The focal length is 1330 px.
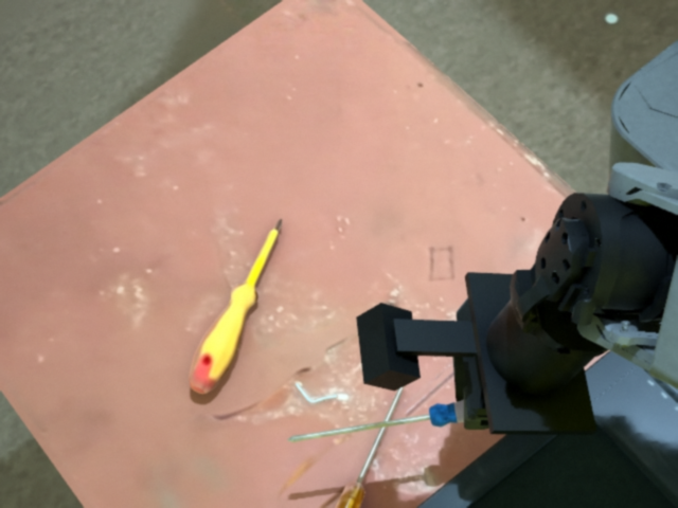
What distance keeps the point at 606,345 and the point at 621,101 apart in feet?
2.198

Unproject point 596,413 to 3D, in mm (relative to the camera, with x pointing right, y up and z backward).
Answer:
(171, -106, -877)

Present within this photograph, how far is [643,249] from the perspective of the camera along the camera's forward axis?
0.659 metres

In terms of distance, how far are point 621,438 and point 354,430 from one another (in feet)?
0.573

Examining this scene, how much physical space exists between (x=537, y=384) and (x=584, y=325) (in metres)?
0.106

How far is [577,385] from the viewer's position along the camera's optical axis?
2.571ft

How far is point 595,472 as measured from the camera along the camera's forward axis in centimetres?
86.5

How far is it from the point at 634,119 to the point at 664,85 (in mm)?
49

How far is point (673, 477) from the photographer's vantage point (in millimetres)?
850

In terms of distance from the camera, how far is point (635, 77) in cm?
131.5

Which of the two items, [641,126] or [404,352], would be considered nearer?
[404,352]

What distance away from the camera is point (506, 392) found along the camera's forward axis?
0.768 metres

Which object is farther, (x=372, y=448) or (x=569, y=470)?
(x=372, y=448)

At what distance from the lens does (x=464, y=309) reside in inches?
31.66

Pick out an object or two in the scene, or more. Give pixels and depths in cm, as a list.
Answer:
- long screwdriver [354,500]: 91.6 cm
- yellow screwdriver [202,377]: 96.4 cm

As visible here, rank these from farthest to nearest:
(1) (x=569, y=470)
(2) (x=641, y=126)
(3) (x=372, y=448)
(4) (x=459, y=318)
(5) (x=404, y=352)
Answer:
(2) (x=641, y=126) → (3) (x=372, y=448) → (1) (x=569, y=470) → (4) (x=459, y=318) → (5) (x=404, y=352)

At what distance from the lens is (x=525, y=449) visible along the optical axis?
34.42 inches

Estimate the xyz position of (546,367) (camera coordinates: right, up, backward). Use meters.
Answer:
(0.116, -0.064, -0.743)
